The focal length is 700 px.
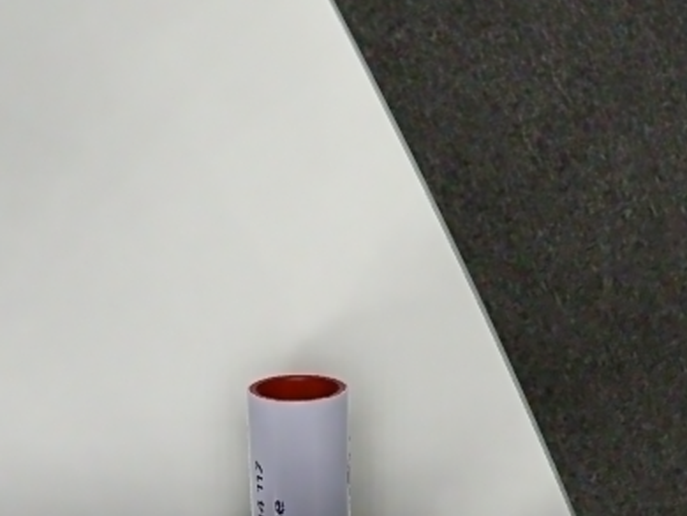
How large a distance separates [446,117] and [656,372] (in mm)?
439

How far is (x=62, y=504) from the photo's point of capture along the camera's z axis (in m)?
0.130

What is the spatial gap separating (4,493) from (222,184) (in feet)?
0.270

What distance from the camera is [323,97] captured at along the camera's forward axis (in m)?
0.118

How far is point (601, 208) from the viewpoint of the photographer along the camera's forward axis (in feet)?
2.773

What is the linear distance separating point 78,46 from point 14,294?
5.0 cm

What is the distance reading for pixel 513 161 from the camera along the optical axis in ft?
2.782

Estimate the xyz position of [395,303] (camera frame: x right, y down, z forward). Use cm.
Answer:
(0.9, 0.8, 12.1)

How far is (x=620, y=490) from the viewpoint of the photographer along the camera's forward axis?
879 millimetres

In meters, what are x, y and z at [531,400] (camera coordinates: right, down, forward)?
(0.245, 0.187, 0.876)

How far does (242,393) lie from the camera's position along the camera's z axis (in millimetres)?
124

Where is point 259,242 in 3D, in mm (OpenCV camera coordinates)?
(-15, -3, 121)

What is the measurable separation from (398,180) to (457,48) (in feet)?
2.539

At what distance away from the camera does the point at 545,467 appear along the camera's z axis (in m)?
0.122

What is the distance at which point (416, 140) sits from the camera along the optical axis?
2.802ft

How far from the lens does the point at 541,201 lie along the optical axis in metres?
0.850
